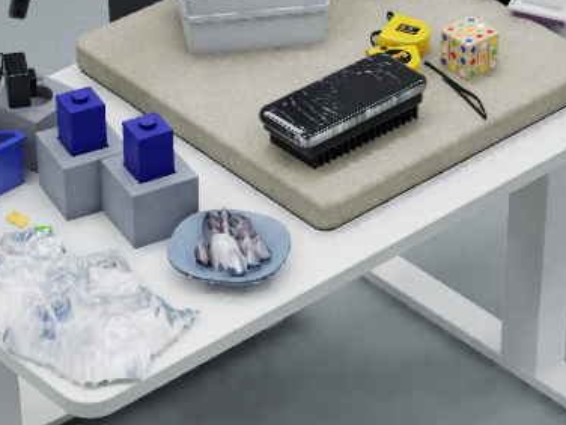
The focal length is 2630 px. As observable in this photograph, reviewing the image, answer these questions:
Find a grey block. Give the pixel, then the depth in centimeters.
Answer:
[82,186], 330.2 centimeters

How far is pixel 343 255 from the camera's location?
326.1 centimetres

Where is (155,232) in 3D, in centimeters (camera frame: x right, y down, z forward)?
(-15.8, 2.5, 327.4)

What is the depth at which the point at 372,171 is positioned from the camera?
131.01 inches

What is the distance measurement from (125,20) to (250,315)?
632 mm

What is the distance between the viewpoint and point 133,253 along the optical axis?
326.5 centimetres

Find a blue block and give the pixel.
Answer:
[143,142]

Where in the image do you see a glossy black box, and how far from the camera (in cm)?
(343, 95), 335.9 cm

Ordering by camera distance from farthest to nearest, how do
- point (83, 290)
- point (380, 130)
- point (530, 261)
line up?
point (530, 261) > point (380, 130) > point (83, 290)

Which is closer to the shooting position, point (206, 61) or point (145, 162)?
point (145, 162)

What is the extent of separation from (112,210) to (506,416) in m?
1.05

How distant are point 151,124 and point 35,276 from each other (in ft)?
0.77

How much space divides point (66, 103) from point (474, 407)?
1.13 meters

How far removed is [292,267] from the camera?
3.24 metres

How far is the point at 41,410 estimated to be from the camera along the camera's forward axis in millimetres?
4049

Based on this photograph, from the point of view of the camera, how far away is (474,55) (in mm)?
3483

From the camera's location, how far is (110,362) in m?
3.06

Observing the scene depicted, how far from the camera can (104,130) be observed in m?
3.30

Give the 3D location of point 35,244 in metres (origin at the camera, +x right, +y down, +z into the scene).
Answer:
(-0.304, 0.040, 3.236)

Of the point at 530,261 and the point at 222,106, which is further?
the point at 530,261
